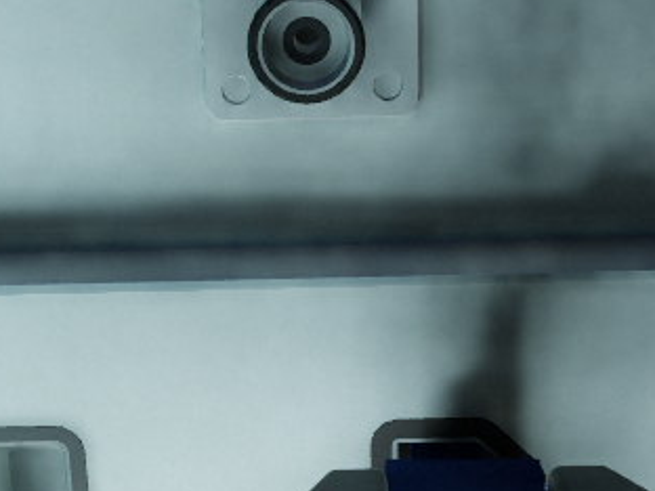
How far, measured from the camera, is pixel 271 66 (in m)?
0.105

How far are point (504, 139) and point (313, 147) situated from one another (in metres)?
0.016

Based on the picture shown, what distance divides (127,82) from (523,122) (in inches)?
1.31

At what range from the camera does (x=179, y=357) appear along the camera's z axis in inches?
4.70

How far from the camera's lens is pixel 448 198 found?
12.4 cm

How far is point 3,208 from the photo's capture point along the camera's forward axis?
125mm

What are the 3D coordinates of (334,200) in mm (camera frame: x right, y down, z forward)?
(1, -4, 124)

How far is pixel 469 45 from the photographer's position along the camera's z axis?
4.73 inches

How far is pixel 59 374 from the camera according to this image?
0.120 m

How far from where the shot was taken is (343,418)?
0.397ft

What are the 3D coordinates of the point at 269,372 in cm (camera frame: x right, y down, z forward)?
(-0.5, 1.0, 12.0)

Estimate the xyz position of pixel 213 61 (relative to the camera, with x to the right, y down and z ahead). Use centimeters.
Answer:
(-0.9, -1.5, 11.9)

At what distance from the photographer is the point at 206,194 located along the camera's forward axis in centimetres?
12.4

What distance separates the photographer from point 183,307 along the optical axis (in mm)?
118
